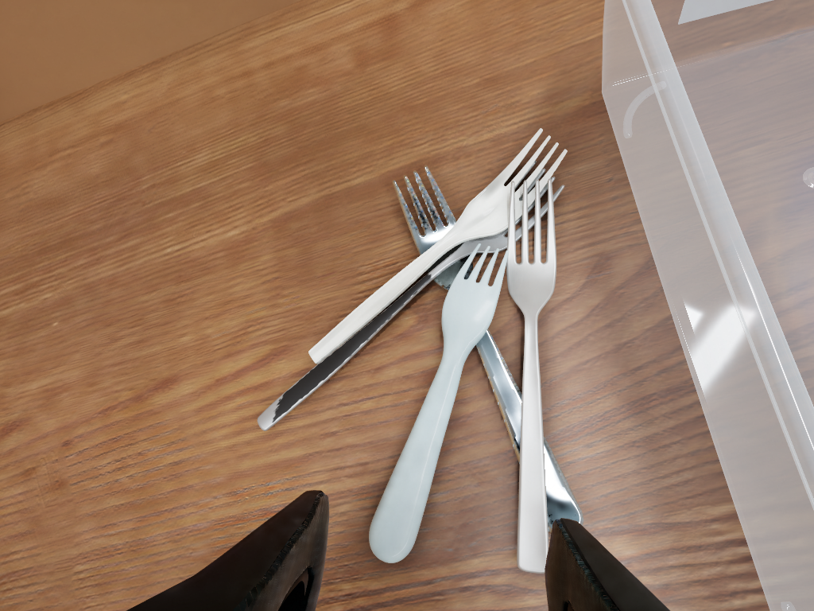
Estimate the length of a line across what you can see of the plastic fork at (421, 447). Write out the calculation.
Real size: about 15.7 cm
Edges: (384, 561), (489, 246)
Size in pixels = sqrt((489 - 384)^2 + (561 - 246)^2) = 332 px
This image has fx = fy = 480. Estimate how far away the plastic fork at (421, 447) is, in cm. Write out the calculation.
Distance from the camera = focal length * real size / size in pixels = 480 * 15.7 / 332 = 22.7 cm
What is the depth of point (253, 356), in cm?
27.0
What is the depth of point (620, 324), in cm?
22.8
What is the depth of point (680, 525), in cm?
19.9
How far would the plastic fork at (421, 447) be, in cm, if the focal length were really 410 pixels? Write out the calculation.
Distance from the camera = focal length * real size / size in pixels = 410 * 15.7 / 332 = 19.4 cm
